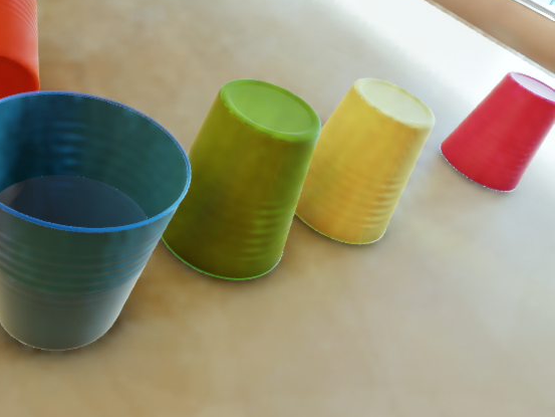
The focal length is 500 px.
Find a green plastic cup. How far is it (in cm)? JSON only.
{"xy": [207, 227], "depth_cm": 24.8}
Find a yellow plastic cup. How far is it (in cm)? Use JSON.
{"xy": [365, 191], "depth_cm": 29.7}
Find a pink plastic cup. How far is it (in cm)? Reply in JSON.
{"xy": [493, 130], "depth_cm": 42.1}
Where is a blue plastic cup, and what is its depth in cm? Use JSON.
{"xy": [65, 180], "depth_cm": 21.4}
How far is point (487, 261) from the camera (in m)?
0.353
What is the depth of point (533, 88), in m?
0.412
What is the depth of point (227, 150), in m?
0.229
